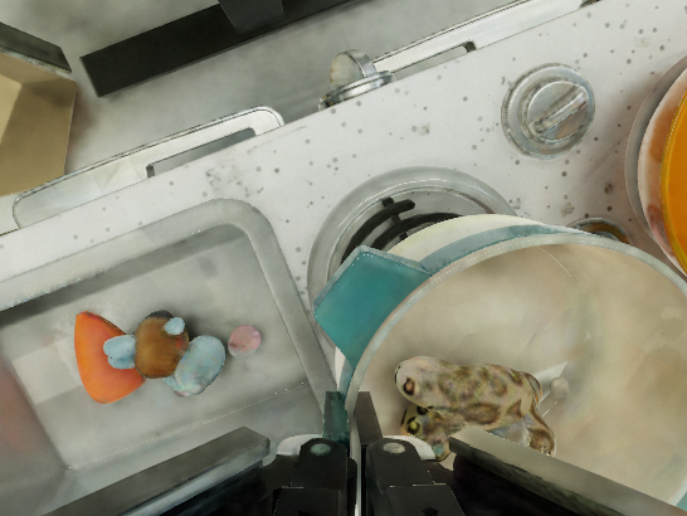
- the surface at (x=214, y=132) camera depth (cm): 36.3
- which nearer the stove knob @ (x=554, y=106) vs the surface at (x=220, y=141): stove knob @ (x=554, y=106)
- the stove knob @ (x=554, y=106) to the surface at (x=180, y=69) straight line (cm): 68.6
